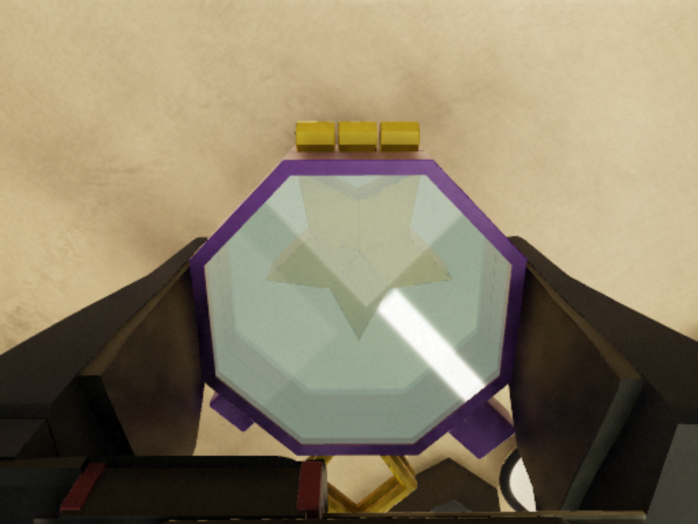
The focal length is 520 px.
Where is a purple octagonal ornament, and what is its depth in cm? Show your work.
Position in the image: (341, 326)
Edges: (253, 188), (449, 433)
Span in the image = √((449 − 253)² + (433 − 188)²) = 314 px
Actual span ≈ 8.0 cm
Distance = focal length × actual span ÷ span in the image = 520 × 8.0 ÷ 314 = 13.2 cm
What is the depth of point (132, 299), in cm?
10.6
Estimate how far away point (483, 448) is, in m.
0.142
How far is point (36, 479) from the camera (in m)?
0.066
